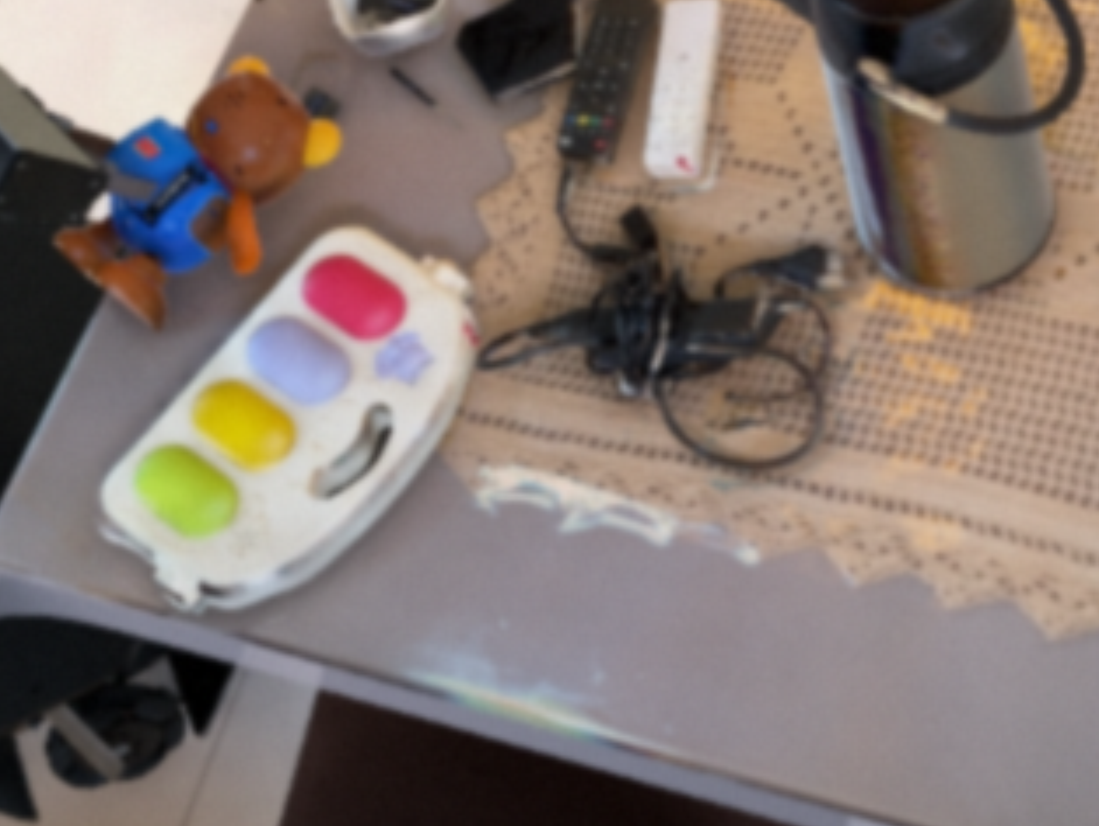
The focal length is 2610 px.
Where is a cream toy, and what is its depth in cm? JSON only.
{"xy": [257, 491], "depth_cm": 174.3}
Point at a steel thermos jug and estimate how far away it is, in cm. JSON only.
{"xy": [922, 68], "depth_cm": 153.0}
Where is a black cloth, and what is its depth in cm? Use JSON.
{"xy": [544, 54], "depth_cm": 190.2}
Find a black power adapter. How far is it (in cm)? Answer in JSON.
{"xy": [729, 327], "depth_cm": 169.8}
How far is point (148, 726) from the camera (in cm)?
248.0
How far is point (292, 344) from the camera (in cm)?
179.3
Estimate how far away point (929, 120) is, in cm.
156.9
